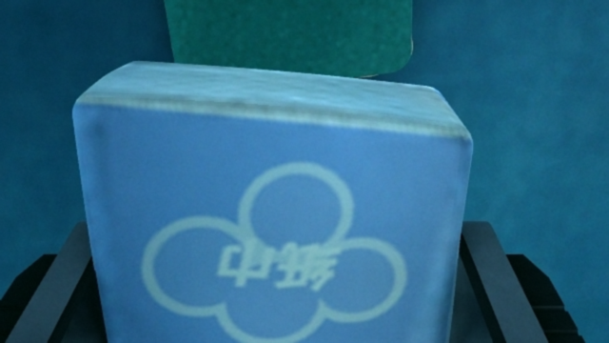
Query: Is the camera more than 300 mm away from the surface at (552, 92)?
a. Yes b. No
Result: b
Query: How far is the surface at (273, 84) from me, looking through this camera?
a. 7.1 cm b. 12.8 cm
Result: a
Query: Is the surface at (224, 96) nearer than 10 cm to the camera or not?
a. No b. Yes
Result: b
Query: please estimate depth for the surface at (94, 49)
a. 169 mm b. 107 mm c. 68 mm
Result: a
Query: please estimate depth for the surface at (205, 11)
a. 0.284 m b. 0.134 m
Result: b
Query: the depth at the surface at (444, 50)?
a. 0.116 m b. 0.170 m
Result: b
